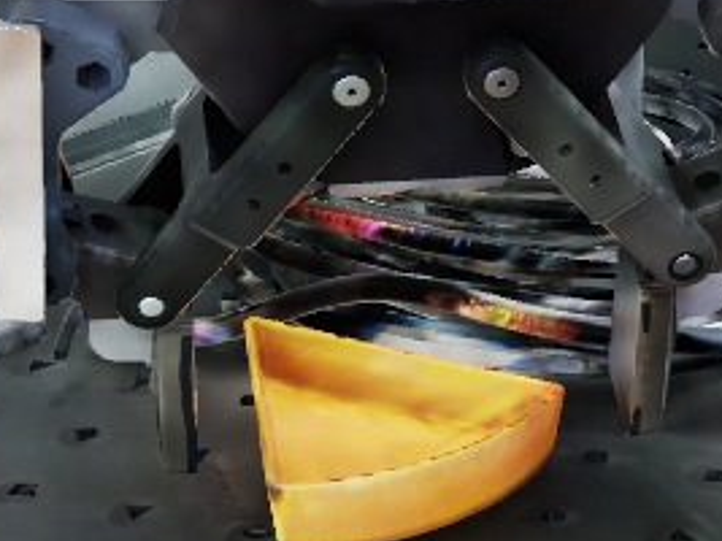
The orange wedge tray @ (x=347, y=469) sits 0.478 meters from the camera.
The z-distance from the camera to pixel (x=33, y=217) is 0.417 meters.
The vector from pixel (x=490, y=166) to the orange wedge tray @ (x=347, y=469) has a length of 0.080 meters.
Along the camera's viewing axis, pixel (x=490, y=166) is 0.427 meters out.
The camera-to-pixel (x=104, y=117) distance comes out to 0.602 meters.
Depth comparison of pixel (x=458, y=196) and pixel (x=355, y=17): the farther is pixel (x=458, y=196).
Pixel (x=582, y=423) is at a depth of 0.506 meters.
